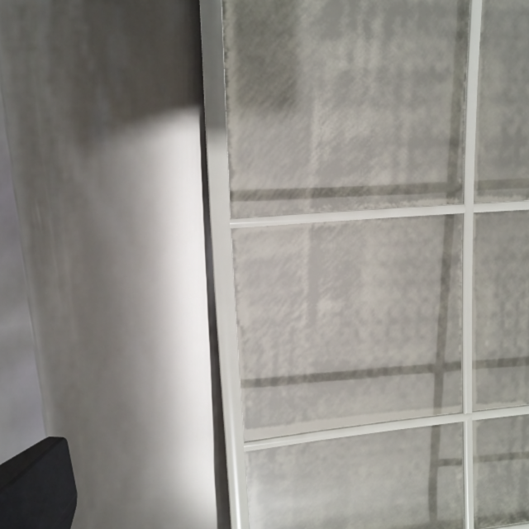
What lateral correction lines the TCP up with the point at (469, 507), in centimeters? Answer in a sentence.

Measured left/right from the fingertips, the point at (469, 507) sits 6.3 centimeters to the right.

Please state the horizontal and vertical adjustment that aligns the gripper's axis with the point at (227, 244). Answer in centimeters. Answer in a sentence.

The in-plane displacement from the gripper axis to the point at (227, 244) amounts to 3.4 centimeters to the left and 2.2 centimeters down.

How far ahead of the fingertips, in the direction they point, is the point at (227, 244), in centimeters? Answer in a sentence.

The forward offset of the point at (227, 244) from the gripper's fingertips along the gripper's axis is 13.8 centimeters.

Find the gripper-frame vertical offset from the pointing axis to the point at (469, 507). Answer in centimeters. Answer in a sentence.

The TCP, moving up or down in the gripper's own frame to center on the point at (469, 507), needs to go 13.5 centimeters down.

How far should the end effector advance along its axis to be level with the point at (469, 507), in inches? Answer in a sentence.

Depth-wise, along the approach, the point at (469, 507) lies in front of the fingers by 4.9 inches.

